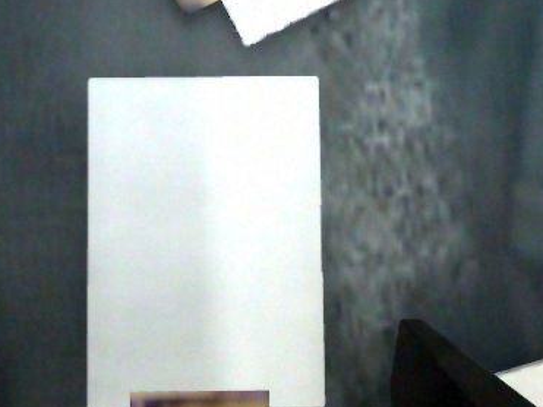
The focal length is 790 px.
Prompt: Along the approach direction, how far must the gripper still advance to reach the white display panel seen at <237, 243>?
Response: roughly 1.1 inches

Prompt: How far is point <357, 95> from where the picture was taken?
Response: roughly 5.7 inches

Prompt: Right or left: which way to slide the gripper toward point <357, 95>?
Response: right

Prompt: Project the fingertip-to-point <483, 180> vector onto the approach axis: how long is it?
Response: roughly 1.5 inches

